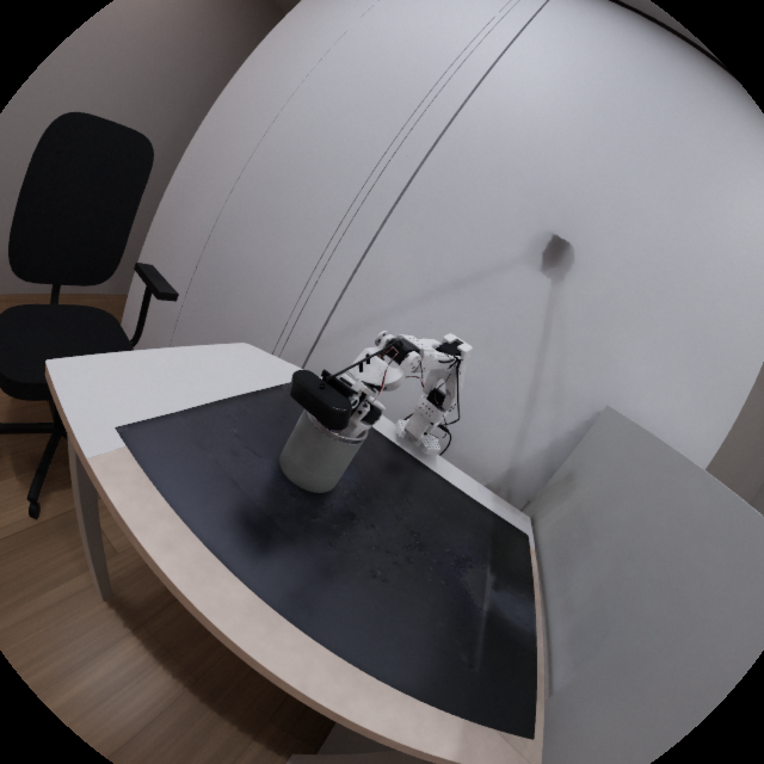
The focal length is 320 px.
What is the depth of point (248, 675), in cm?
57.8
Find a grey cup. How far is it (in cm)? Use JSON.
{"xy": [305, 462], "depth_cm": 38.4}
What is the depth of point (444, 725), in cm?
17.3
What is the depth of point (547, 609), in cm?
37.4
